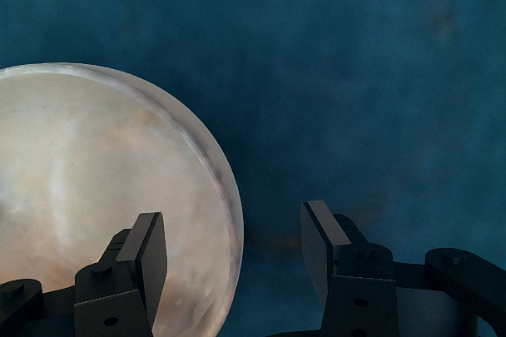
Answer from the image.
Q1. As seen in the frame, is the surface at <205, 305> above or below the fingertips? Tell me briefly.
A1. The surface at <205, 305> appears below the fingertips in the frame.

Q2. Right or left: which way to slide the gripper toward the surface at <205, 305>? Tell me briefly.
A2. My answer: left.

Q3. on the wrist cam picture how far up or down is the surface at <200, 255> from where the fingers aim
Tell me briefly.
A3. Jog 2.4 centimetres down.

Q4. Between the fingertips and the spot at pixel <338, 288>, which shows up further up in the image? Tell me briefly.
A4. The fingertips are further up in the image.

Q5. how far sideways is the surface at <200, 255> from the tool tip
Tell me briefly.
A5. From here, 1.3 centimetres to the left.

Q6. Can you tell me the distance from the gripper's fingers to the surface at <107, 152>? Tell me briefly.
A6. The fingertips are 7.9 centimetres from the surface at <107, 152>.

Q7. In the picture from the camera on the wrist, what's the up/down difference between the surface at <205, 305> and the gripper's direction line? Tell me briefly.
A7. The surface at <205, 305> is 3.5 centimetres down.

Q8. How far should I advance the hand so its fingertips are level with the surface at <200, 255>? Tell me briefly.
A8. About 3.9 centimetres.

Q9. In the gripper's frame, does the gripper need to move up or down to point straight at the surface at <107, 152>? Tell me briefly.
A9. It's up.

